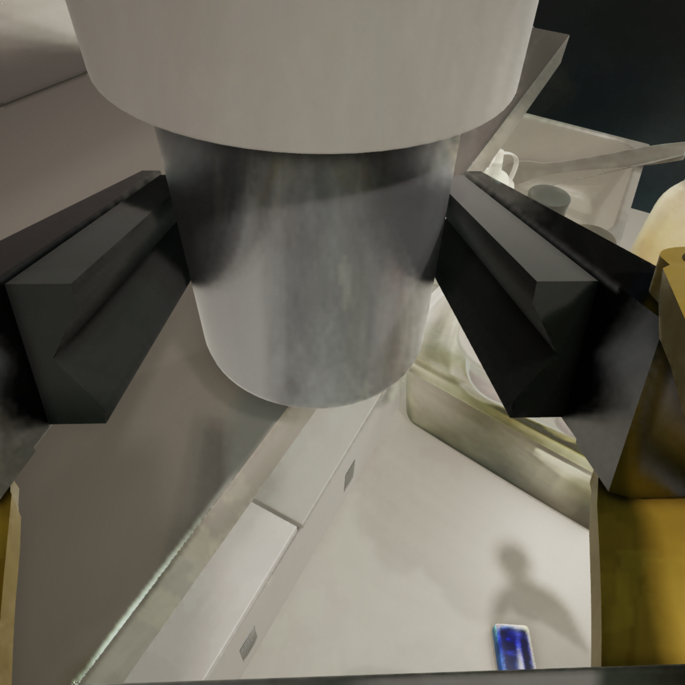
Prompt: Estimate depth: the point at (340,197). Answer in centimetres. Round it.
Response: Roughly 8 cm from the viewpoint.

Prompt: Estimate depth: the point at (585,180). Answer in centimetres. Round it.
Response: Roughly 86 cm from the viewpoint.

Prompt: Estimate depth: the point at (139,276). Answer in centimetres. Round it.
Response: Roughly 9 cm from the viewpoint.

Prompt: Estimate depth: the point at (604,446). Answer in centimetres. Round it.
Response: Roughly 6 cm from the viewpoint.

Prompt: Estimate depth: the point at (63,400). Answer in centimetres. Round it.
Response: Roughly 7 cm from the viewpoint.

Prompt: Estimate depth: the point at (406,88). Answer in centimetres. Round it.
Response: Roughly 6 cm from the viewpoint.

